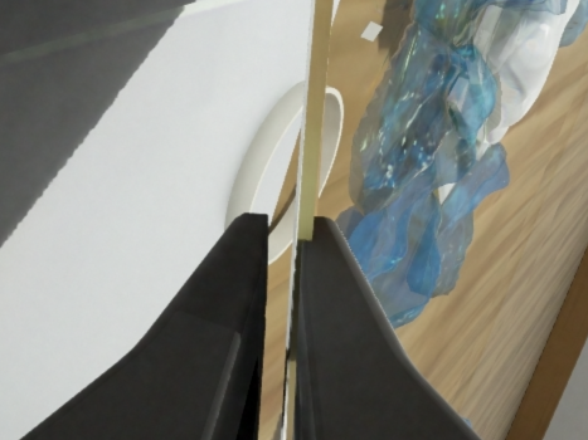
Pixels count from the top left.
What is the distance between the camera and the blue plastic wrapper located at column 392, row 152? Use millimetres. 552
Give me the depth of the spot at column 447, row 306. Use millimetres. 1045
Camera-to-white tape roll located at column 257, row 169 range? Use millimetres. 420
